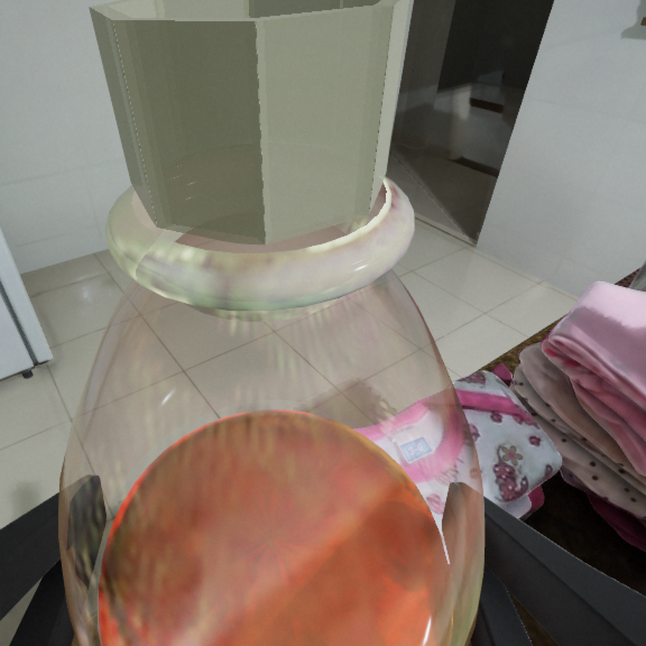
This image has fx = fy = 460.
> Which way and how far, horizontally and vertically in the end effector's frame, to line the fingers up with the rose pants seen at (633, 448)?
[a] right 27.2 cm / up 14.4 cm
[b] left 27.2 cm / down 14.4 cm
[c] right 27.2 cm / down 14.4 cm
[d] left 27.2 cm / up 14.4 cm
[c] right 27.2 cm / down 14.4 cm
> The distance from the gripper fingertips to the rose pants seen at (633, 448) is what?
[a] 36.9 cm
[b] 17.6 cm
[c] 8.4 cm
[a] 36.9 cm
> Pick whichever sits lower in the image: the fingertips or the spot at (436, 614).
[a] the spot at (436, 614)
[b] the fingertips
[a] the spot at (436, 614)
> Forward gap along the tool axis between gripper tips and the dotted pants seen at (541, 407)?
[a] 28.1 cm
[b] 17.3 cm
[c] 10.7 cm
[a] 28.1 cm
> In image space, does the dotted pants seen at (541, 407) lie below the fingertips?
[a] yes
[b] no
[b] no
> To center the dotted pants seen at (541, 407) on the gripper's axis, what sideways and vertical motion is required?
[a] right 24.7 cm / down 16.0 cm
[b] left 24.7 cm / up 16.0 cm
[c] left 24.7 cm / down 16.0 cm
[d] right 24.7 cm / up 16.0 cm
[a] right 24.7 cm / down 16.0 cm
